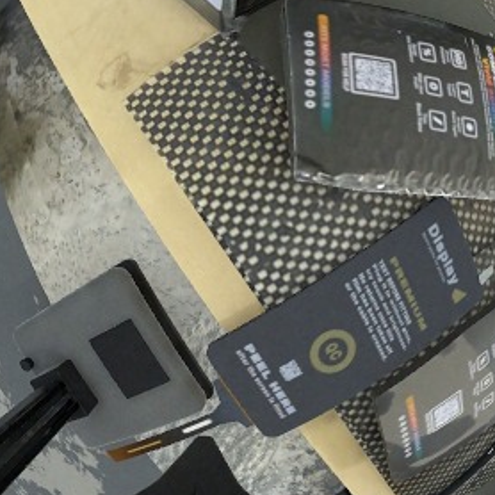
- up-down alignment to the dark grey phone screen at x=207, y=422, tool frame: 5.0 cm down.
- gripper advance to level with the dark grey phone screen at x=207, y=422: 8.4 cm.
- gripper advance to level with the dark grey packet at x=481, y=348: 6.3 cm.
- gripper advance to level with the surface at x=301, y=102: 5.4 cm.
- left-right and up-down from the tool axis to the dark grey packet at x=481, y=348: 16.3 cm right, then 1.1 cm down.
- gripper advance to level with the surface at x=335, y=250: 8.1 cm.
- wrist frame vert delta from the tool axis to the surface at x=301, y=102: 11.7 cm up.
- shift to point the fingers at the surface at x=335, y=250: 6.3 cm right, then 5.1 cm up.
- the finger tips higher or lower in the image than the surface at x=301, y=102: Lower.
